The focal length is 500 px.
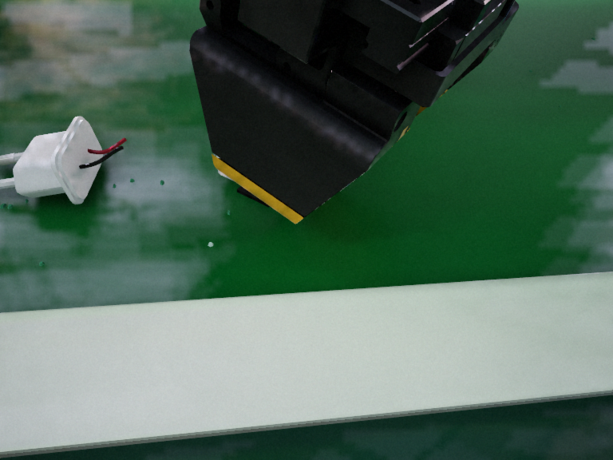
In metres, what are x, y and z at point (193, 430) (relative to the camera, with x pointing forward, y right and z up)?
(0.121, -0.027, -0.048)

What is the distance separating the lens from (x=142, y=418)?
0.122 m

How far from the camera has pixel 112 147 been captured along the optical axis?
0.641ft

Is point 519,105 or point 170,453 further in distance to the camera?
point 519,105

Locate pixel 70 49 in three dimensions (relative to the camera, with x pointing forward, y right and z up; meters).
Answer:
(0.295, -0.138, 0.106)

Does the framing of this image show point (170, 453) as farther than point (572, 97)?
No

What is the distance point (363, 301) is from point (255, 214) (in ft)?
0.205

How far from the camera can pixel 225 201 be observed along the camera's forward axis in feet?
0.655

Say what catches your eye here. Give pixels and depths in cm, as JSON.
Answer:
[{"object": "white adapter plug", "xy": [73, 160], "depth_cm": 18.7}]

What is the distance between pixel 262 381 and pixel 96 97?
7.44 inches

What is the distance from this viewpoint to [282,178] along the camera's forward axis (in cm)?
14.5

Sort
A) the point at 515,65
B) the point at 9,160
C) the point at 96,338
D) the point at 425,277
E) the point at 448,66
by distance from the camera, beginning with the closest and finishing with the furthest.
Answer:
1. the point at 448,66
2. the point at 96,338
3. the point at 425,277
4. the point at 9,160
5. the point at 515,65

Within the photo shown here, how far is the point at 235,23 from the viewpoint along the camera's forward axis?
13.8 centimetres

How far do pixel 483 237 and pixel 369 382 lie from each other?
86 mm

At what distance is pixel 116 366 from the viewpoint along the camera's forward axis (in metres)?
0.132

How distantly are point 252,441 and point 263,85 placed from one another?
0.292 feet

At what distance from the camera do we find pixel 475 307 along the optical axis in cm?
15.3

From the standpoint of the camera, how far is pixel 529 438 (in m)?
0.126
